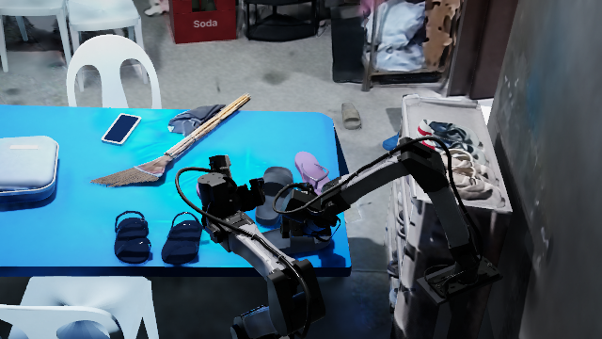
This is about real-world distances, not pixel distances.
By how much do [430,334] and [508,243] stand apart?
0.448m

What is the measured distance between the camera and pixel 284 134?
2.479m

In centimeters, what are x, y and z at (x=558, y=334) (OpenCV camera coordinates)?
(74.9, 48.1, 208.4)

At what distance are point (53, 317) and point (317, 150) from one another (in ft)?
3.281

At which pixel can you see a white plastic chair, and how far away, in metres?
(97, 47), 2.984 metres

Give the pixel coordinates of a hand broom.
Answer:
(159, 167)

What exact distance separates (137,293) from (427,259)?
0.971m

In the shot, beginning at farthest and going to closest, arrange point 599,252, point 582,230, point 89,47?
1. point 89,47
2. point 582,230
3. point 599,252

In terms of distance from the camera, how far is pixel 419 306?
256.4 centimetres

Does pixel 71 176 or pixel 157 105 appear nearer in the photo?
pixel 71 176

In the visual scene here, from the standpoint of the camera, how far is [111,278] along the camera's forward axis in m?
2.386

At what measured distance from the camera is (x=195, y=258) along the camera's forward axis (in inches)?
77.40

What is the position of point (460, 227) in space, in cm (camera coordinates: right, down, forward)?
(40.0, 14.5, 179.4)

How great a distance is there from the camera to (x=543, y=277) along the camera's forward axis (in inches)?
88.59

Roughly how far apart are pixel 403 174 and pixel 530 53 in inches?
43.66

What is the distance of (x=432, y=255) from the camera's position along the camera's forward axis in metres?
2.417

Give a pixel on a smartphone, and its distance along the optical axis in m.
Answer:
(114,133), 2.422 m

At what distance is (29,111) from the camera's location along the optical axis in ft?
8.305

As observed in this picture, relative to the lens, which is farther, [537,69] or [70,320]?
[537,69]

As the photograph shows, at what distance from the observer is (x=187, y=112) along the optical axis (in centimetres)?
253.2

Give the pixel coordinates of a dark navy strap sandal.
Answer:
[188,247]
